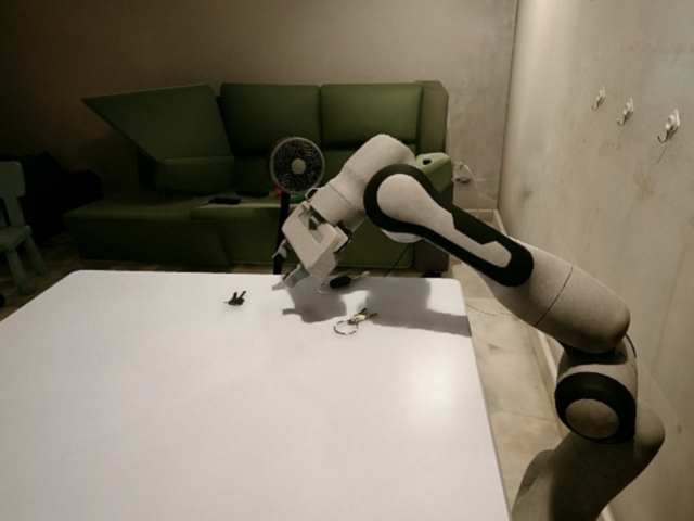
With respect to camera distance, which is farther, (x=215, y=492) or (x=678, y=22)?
(x=678, y=22)

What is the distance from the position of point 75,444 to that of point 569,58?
1.835 m

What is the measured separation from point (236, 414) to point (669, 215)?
2.976 ft

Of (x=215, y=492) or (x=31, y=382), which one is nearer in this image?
(x=215, y=492)

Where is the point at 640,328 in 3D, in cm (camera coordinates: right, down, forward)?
(65.4, 15.1, 106.4)

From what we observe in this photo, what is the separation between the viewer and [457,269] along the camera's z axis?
263.3cm

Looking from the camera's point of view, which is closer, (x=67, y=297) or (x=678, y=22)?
(x=67, y=297)

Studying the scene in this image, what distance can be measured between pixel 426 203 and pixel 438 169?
66.58 inches

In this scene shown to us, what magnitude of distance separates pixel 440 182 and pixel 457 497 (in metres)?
1.974

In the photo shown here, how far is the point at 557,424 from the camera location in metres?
1.559

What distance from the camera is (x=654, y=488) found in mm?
974

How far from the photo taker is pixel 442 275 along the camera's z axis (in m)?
2.578

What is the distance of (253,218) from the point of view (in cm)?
249.2

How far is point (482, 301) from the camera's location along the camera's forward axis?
2309 millimetres

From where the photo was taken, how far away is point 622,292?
1.164 metres

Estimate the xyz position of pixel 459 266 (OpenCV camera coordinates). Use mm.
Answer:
(628, 33, 2670)

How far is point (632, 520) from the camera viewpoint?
1065 millimetres
